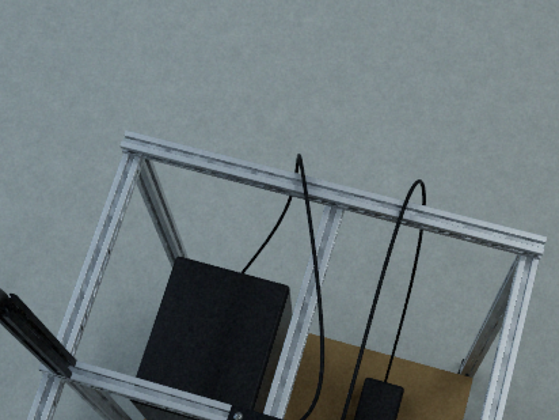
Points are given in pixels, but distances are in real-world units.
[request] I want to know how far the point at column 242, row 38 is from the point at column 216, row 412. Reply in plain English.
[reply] The vector from the point at column 242, row 38 to the point at column 216, row 412 has a length of 103cm.
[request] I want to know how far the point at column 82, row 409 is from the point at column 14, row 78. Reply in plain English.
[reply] The vector from the point at column 82, row 409 to the point at column 14, row 78 has a length of 62cm.
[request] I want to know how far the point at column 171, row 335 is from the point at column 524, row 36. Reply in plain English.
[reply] The vector from the point at column 171, row 335 to the point at column 524, row 36 has a length of 91cm.
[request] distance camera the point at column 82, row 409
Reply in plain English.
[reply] The camera's distance to the point at column 82, row 409 comes out to 179cm.
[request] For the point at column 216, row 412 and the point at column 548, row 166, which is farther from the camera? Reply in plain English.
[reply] Between the point at column 216, row 412 and the point at column 548, row 166, the greater distance from the camera belongs to the point at column 548, row 166.
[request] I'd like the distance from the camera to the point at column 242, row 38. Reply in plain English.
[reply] In this image, the depth of the point at column 242, row 38 is roughly 202cm.
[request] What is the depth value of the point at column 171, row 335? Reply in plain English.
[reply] Seen from the camera, the point at column 171, row 335 lies at a depth of 147cm.
